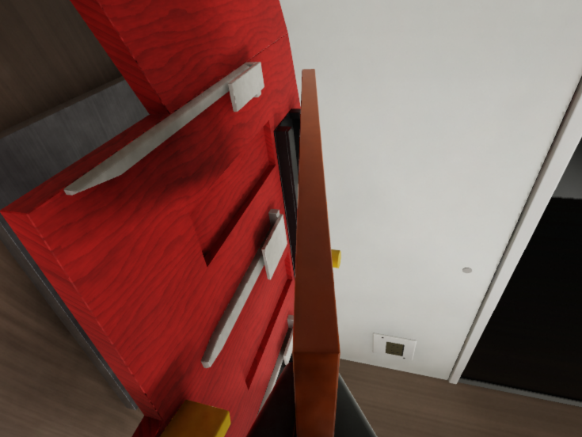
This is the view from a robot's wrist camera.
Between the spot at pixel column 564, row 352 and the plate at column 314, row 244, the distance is 1045 millimeters.
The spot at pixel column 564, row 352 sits 831 millimeters from the camera.
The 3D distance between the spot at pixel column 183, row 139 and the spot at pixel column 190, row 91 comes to 21 millimeters.
